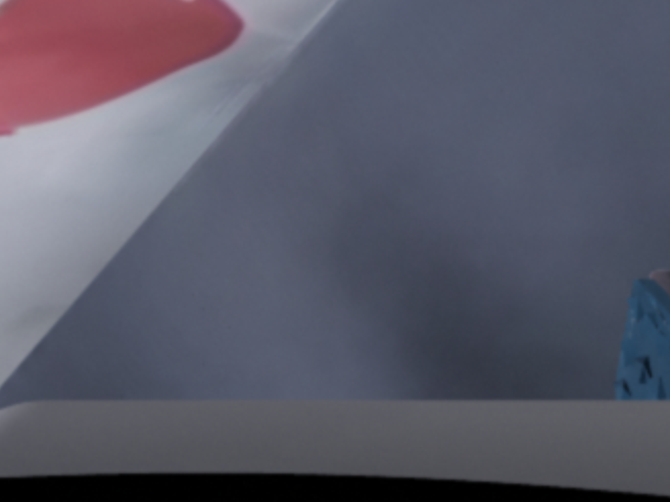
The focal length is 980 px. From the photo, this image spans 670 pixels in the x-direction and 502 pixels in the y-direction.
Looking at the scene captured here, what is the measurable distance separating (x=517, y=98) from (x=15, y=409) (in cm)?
27.2

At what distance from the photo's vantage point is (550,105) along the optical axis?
0.28 metres

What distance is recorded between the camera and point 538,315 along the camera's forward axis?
11.02 inches

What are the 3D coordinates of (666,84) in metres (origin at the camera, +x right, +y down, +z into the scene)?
(0.084, -0.044, 0.263)

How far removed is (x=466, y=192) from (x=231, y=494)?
27.0 cm

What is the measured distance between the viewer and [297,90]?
326 millimetres

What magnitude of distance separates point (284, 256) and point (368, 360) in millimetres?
45

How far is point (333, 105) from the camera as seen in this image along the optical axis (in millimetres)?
318

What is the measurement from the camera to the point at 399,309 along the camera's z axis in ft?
0.99

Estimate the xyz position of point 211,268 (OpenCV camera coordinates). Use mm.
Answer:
(-44, 6, 344)

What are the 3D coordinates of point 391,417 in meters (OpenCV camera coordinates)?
(0.001, 0.004, 0.023)

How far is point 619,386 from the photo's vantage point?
13.2 cm

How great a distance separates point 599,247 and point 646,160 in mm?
26

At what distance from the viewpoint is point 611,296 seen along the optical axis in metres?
0.27

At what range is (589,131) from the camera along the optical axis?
0.896 ft

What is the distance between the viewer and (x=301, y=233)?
323mm
